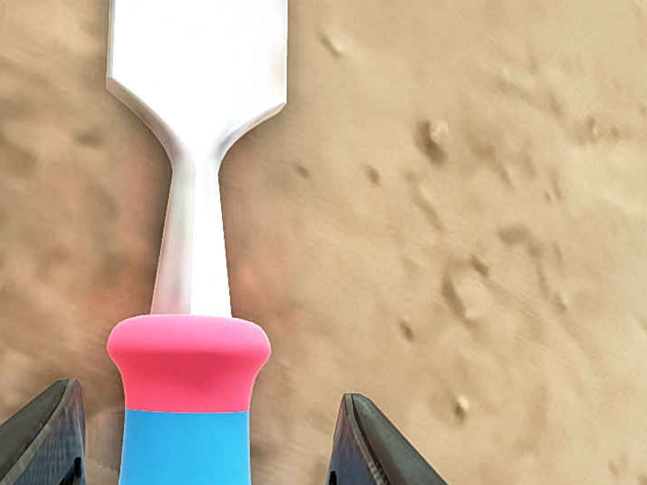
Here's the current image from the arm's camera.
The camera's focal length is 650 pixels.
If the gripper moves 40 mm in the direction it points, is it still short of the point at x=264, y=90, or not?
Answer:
Yes
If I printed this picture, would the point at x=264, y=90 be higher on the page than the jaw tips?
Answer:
Yes
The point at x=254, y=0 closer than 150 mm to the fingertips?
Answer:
Yes
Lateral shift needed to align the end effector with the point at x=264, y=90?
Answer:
Right 10 mm
